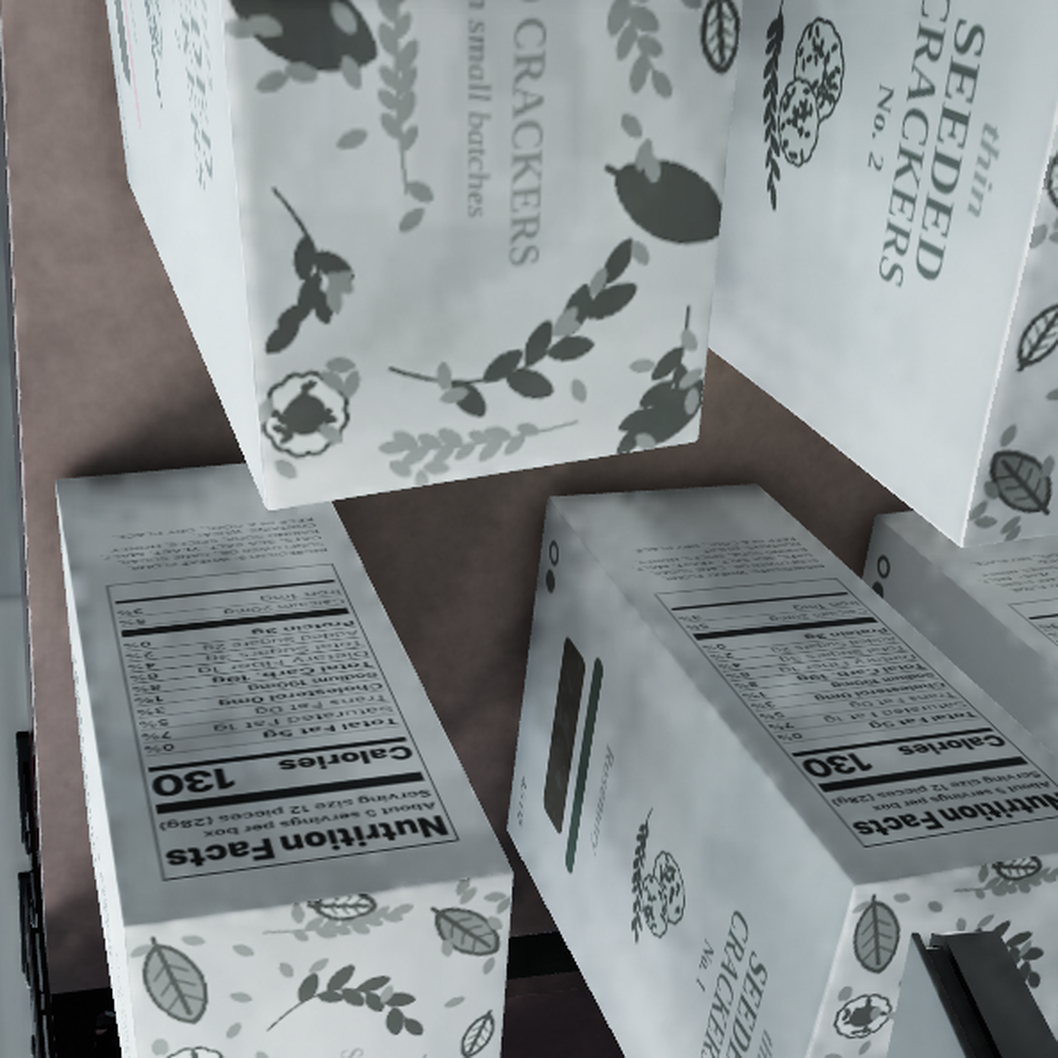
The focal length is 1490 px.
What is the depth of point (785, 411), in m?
0.431
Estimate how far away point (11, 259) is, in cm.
35.6
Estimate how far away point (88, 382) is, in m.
0.371
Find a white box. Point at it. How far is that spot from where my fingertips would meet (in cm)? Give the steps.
Where the fingertips would meet: pixel (406, 961), depth ≈ 14.8 cm
White box: pixel (307, 919), depth ≈ 24.8 cm
Forward = object depth − fingertip depth = 24.8 − 14.8 = 10.0 cm
Right of the fingertips ≈ -1.8 cm
Down from the fingertips ≈ 1.4 cm
Total distance = √(forward² + right² + down²) = √(10.0² + (-1.8)² + 1.4²) = 10.3 cm
